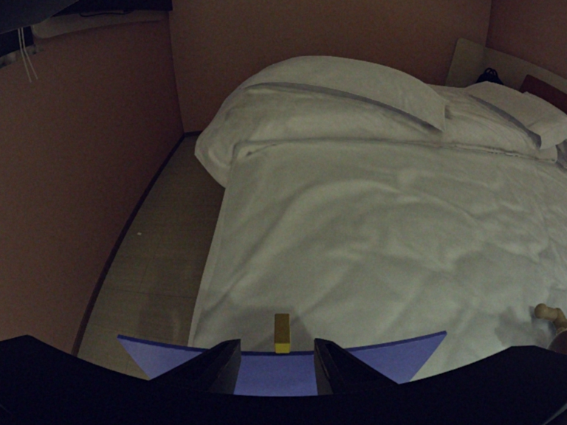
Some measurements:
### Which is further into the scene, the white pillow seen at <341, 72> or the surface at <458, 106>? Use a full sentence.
When the white pillow seen at <341, 72> and the surface at <458, 106> are compared by camera distance, the farther is the surface at <458, 106>.

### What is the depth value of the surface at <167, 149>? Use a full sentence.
The depth of the surface at <167, 149> is 1761 mm.

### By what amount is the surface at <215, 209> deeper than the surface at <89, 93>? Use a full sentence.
Along the depth axis, the surface at <215, 209> lies beyond the surface at <89, 93> by 546 mm.

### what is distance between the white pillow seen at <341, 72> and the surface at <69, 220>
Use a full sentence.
The estimated distance from the surface at <69, 220> to the white pillow seen at <341, 72> is 1209 mm.

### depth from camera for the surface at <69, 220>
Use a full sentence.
The distance between the lens and the surface at <69, 220> is 764 mm.

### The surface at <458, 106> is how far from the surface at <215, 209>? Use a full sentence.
Measured point to point, the surface at <215, 209> and the surface at <458, 106> are 1408 mm apart.

